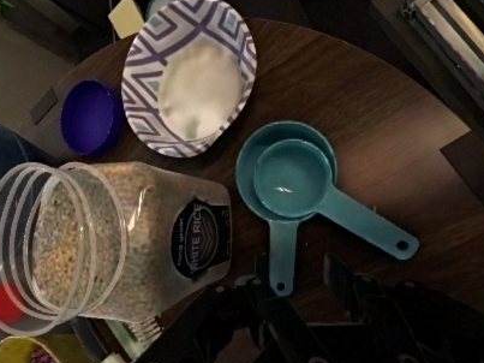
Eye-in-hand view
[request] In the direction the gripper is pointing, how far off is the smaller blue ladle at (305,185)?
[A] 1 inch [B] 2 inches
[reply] B
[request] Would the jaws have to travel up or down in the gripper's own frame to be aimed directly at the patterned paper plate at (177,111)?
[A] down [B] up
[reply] B
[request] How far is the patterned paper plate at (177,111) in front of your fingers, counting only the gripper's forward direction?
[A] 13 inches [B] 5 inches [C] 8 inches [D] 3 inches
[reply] B
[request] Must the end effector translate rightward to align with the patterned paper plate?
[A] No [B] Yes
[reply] A
